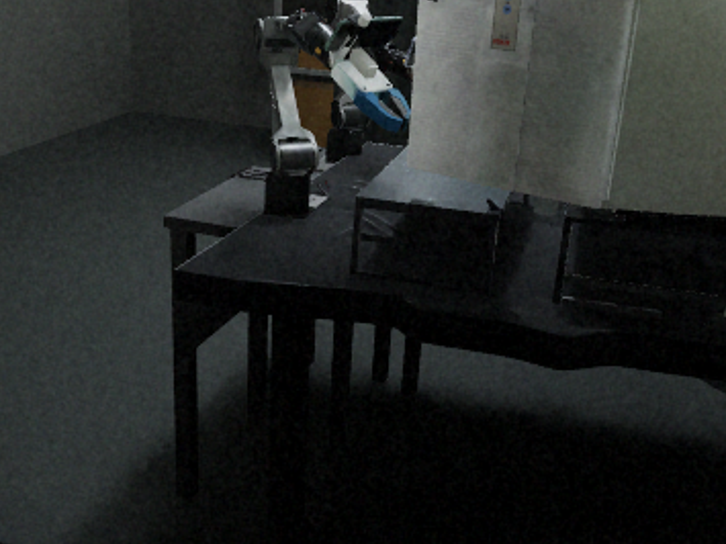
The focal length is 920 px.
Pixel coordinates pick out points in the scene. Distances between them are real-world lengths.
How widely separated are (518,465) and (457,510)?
0.916ft

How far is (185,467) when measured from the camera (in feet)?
7.153

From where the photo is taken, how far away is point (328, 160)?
8.154 feet

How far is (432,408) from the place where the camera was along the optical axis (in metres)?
2.701

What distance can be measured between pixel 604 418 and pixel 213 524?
1.205m

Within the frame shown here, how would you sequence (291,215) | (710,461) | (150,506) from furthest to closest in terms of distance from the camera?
(710,461) > (150,506) > (291,215)

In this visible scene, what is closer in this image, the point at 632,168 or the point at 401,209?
the point at 632,168

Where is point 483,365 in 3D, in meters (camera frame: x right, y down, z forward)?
(0.382, 0.297, 2.976)

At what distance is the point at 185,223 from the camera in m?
1.936

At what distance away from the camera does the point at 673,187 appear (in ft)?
4.676

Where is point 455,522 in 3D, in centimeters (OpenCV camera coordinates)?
(21.6, 59.4, 220.6)

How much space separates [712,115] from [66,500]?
5.405ft

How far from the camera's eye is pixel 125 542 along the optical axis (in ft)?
6.699

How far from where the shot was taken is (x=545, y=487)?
2367 millimetres

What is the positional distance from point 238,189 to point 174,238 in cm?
24.8

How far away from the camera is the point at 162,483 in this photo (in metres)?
2.260

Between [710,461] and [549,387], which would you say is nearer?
[710,461]

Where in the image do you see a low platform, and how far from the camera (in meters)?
(418, 193), 1.646 meters
